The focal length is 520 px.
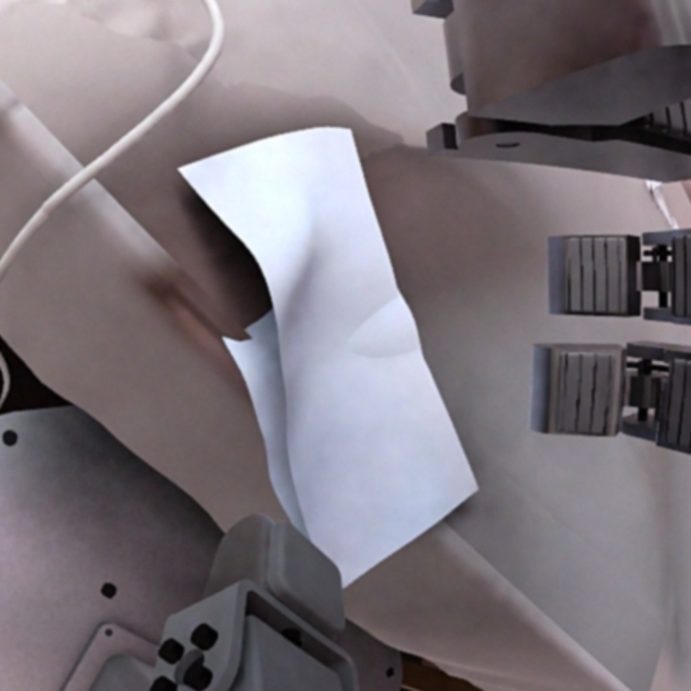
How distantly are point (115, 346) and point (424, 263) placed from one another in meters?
0.122

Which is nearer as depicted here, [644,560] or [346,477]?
[346,477]

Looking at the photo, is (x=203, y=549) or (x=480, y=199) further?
(x=203, y=549)

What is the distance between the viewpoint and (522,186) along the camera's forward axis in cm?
27.9

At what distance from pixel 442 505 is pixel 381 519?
0.99 inches

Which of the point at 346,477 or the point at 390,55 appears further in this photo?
the point at 390,55

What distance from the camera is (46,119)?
120 mm

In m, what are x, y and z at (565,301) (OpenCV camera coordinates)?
(0.062, -0.012, 0.137)

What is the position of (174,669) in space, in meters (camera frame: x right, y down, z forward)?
(-0.025, 0.047, 0.063)

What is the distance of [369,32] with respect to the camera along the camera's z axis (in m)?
0.227

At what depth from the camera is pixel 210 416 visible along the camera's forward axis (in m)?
0.180

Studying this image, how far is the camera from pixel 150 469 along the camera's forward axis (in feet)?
1.329

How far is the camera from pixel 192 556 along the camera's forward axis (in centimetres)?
40.7

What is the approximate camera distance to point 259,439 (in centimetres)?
17.6

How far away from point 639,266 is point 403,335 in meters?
0.082

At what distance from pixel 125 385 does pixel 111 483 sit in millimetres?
228

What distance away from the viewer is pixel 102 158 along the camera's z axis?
0.373 ft
